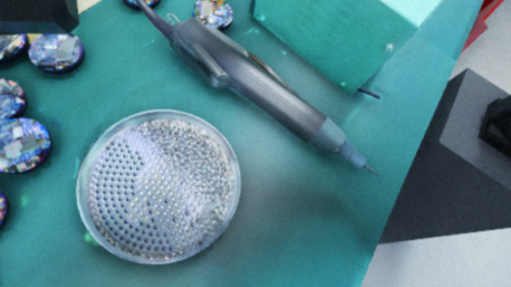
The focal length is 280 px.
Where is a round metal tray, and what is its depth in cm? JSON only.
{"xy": [162, 220], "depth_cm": 21.0}
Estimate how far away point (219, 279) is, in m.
0.209
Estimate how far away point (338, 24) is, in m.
0.253
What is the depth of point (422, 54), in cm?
35.3
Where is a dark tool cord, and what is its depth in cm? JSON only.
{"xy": [152, 15], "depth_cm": 26.2}
